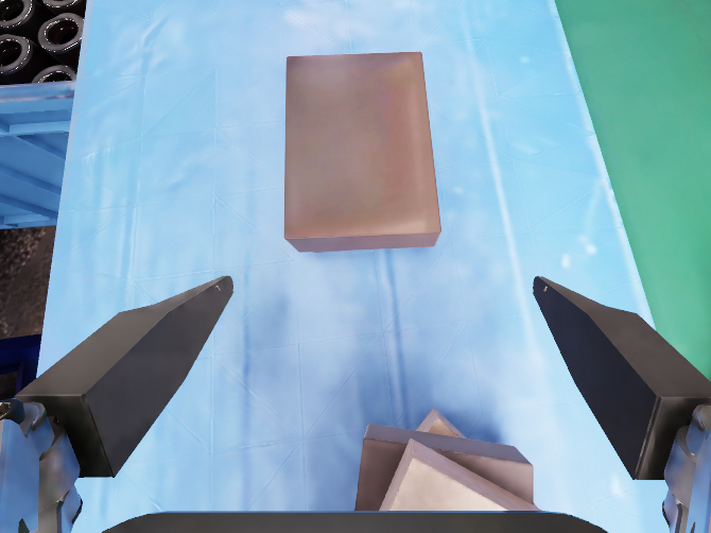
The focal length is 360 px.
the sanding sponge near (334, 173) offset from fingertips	Left by 2.7cm, then up by 2.7cm, then forward by 5.8cm
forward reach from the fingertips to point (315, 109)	7.8cm
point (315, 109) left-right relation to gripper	Left
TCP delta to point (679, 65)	Right by 21.4cm, then up by 8.8cm, then forward by 16.8cm
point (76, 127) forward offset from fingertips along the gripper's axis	13.5cm
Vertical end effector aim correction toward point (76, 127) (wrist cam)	Up
